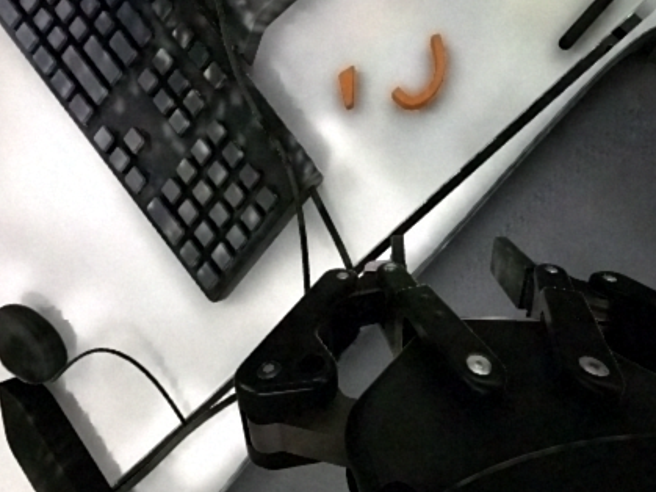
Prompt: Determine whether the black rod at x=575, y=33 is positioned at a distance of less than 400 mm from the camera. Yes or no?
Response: yes

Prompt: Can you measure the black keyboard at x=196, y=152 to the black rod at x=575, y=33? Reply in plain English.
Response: Straight line: 312 mm.

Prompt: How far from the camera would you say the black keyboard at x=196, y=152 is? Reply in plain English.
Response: The camera is 239 mm from the black keyboard at x=196, y=152.

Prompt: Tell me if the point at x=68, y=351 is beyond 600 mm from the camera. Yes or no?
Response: no

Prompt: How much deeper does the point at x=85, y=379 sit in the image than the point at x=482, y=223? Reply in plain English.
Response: About 75 mm further away.

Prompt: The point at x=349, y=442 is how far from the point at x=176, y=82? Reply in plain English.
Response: ~268 mm

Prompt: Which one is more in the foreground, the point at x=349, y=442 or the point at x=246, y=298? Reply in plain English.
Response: The point at x=349, y=442.

